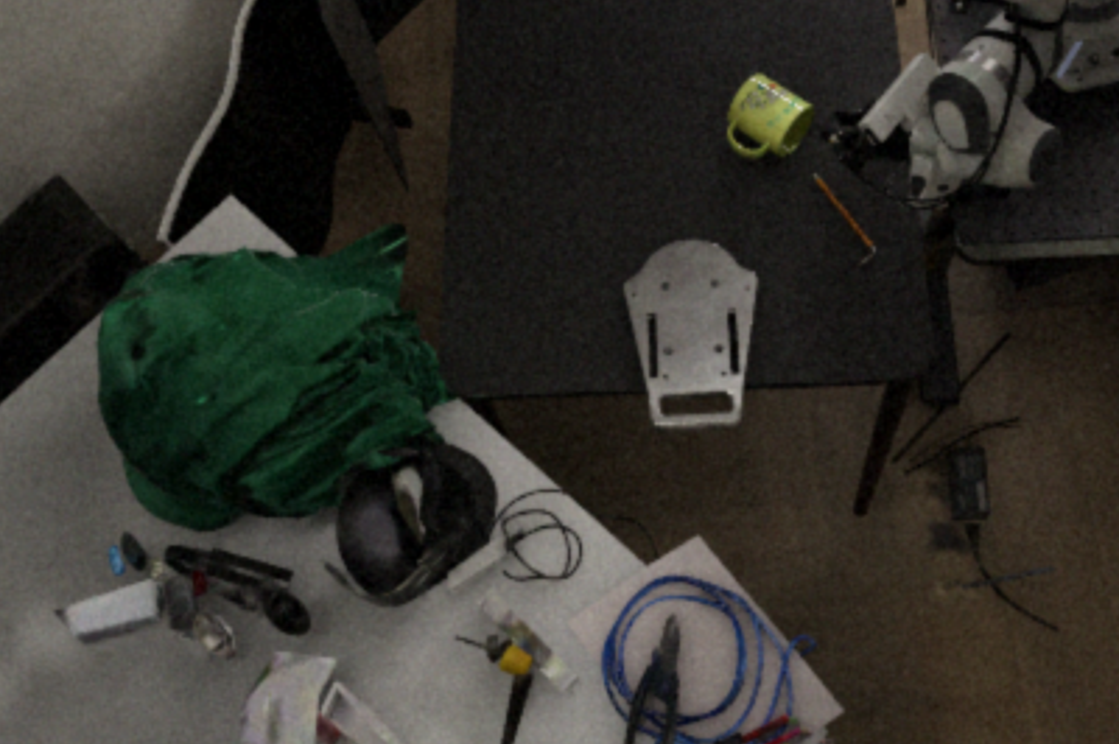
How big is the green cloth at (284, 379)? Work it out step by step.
Physical size ≈ 44.8 cm
Opposite edges: (97, 407), (435, 358)
Size in pixels = √((435 - 97)² + (407 - 358)²) = 342 px
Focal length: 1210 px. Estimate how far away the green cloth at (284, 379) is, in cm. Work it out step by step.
Depth = focal length × physical size / size in pixels = 1210 × 44.8 / 342 = 158.5 cm
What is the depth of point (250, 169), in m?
2.338
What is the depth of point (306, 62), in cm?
256.0
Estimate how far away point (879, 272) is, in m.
1.705
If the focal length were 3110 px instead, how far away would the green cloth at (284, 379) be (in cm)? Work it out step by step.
Depth = focal length × physical size / size in pixels = 3110 × 44.8 / 342 = 407.4 cm
